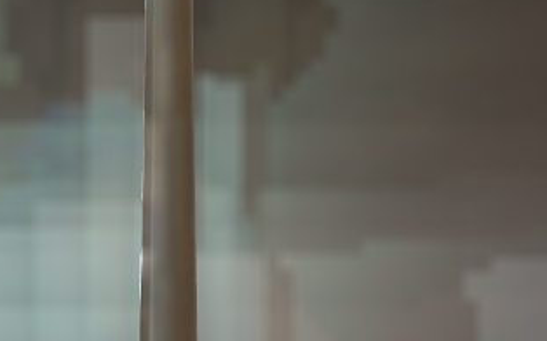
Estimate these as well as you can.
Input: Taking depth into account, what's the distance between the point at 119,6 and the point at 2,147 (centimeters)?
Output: approximately 3.1 centimetres
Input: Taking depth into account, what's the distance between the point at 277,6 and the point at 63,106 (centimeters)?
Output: approximately 3.8 centimetres
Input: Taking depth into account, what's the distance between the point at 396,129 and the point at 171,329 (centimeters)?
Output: approximately 9.1 centimetres
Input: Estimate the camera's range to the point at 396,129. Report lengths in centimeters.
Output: approximately 19.8 centimetres
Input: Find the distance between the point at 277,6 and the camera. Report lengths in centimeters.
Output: approximately 20.8 centimetres
